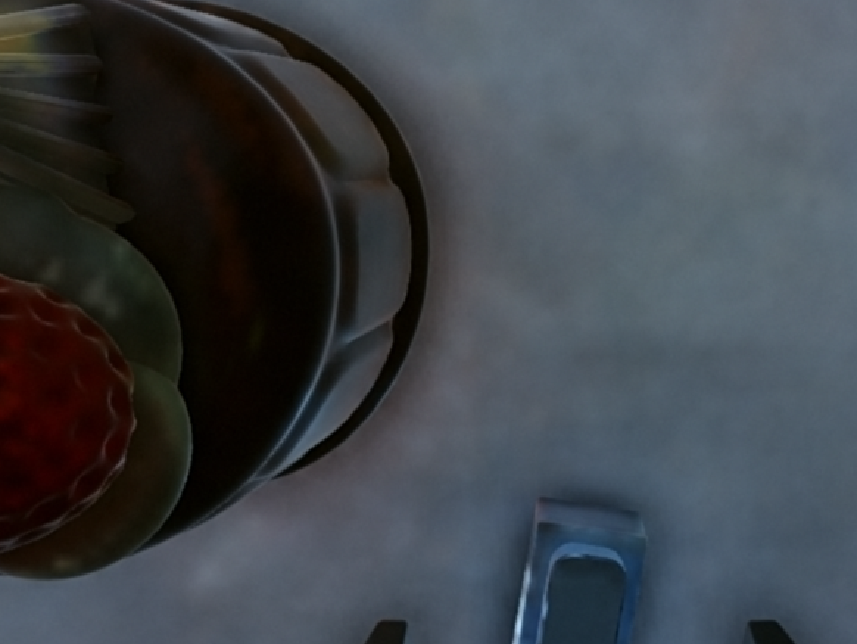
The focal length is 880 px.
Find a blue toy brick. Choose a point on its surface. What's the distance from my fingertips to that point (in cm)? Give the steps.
Where the fingertips would meet: at (576, 643), depth ≈ 12.5 cm
Blue toy brick: at (579, 609), depth ≈ 12.2 cm
Ahead = object depth − fingertip depth = 12.2 − 12.5 = -0.3 cm
Right of the fingertips ≈ 0.0 cm
Down from the fingertips ≈ -0.6 cm
Straight-line distance = √(ahead² + right² + down²) = √((-0.3)² + 0.0² + (-0.6)²) = 0.7 cm
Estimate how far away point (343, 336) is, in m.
0.084
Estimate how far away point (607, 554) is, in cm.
12.3
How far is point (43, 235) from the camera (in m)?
0.063
